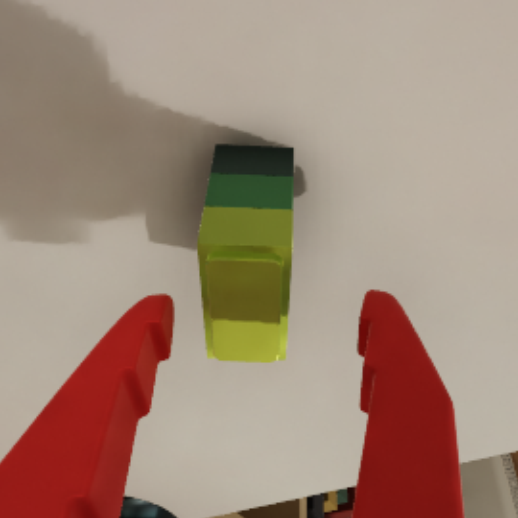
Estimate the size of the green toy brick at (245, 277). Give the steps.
Actual size ≈ 4.2 cm
Edge pixels: (245, 146), (245, 362)
Size in pixels = 362 - 146 = 216 px
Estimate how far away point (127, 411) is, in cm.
9.2
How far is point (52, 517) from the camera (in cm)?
7.2
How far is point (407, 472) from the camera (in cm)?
7.6
